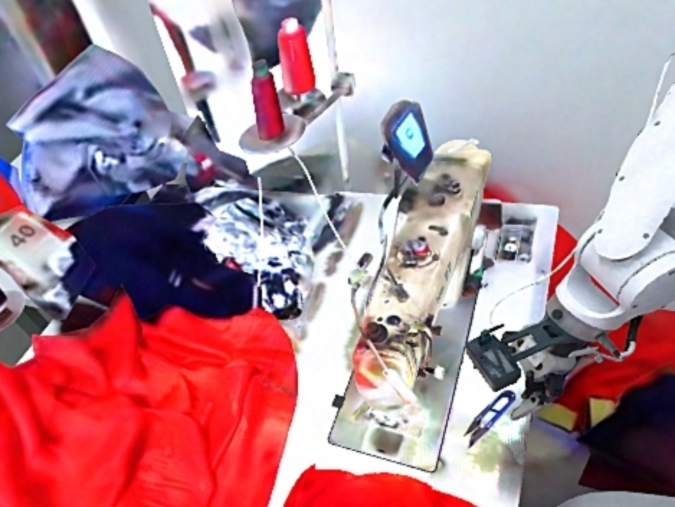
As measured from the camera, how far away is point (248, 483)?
694mm

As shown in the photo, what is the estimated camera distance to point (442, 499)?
0.662m

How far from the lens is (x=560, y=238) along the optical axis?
53.91 inches

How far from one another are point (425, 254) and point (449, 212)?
4.38 inches

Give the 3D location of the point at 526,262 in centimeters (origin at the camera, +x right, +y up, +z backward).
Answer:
(36.1, -3.5, -102.8)

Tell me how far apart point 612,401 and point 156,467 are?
1280mm

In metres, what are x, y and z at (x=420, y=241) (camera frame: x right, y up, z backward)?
(0.113, 0.008, -0.745)

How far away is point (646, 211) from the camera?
1.807 ft

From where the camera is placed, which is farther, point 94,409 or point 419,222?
point 419,222

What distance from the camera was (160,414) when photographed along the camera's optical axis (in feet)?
2.296

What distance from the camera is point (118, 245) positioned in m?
1.059

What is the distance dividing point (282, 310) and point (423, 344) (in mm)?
376

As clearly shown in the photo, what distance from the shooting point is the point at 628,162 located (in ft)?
1.944

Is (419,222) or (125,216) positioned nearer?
(419,222)

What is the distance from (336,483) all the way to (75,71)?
4.488 ft

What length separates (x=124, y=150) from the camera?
1.276 meters

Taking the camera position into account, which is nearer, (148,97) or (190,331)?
(190,331)
